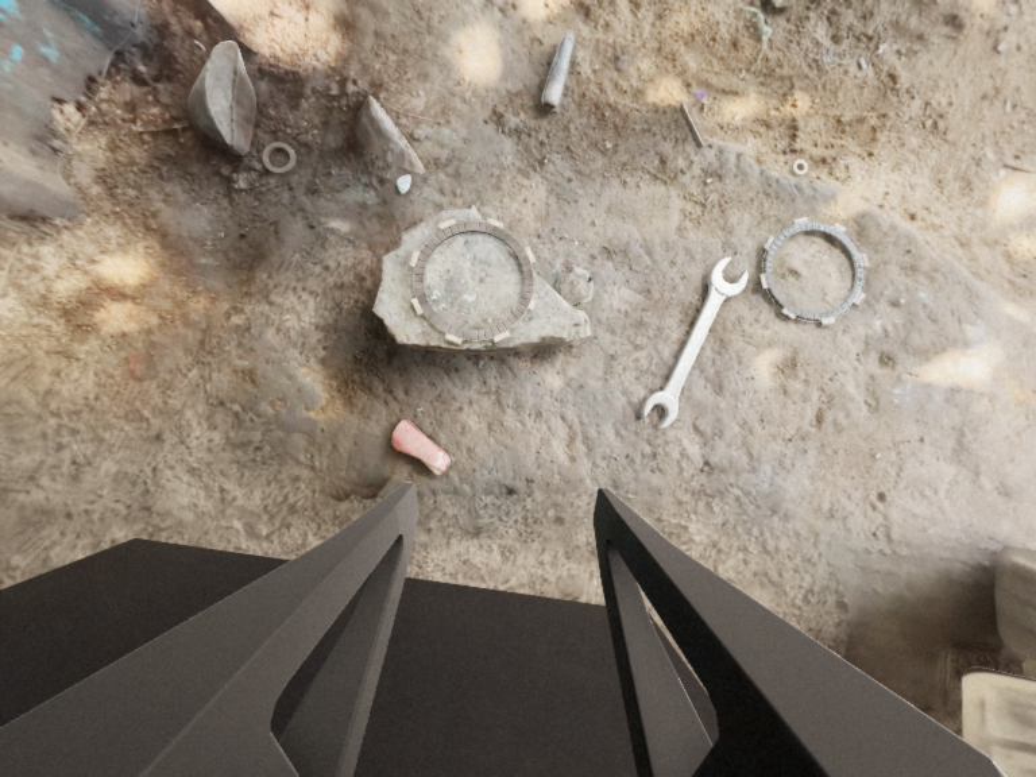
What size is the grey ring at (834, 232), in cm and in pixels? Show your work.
Real span ≈ 11.6 cm
Opposite edges: (762, 262), (864, 280)
Span in pixels = √((864 - 762)² + (280 - 262)²) = 104 px
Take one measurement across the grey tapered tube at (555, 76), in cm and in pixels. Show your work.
Real span ≈ 8.6 cm
Opposite edges: (547, 109), (569, 29)
Span in pixels = √((569 - 547)² + (109 - 29)²) = 83 px
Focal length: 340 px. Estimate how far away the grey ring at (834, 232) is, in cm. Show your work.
Depth = focal length × real span / span in pixels = 340 × 11.6 / 104 = 37.9 cm
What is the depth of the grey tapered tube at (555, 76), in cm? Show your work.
Depth = focal length × real span / span in pixels = 340 × 8.6 / 83 = 35.2 cm
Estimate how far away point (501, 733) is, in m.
0.186
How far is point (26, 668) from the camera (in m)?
0.175
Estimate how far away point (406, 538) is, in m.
0.096
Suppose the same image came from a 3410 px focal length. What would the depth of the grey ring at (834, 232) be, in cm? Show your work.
Depth = focal length × real span / span in pixels = 3410 × 11.6 / 104 = 380.3 cm
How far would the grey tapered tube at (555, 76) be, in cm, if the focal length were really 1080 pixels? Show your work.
Depth = focal length × real span / span in pixels = 1080 × 8.6 / 83 = 111.9 cm
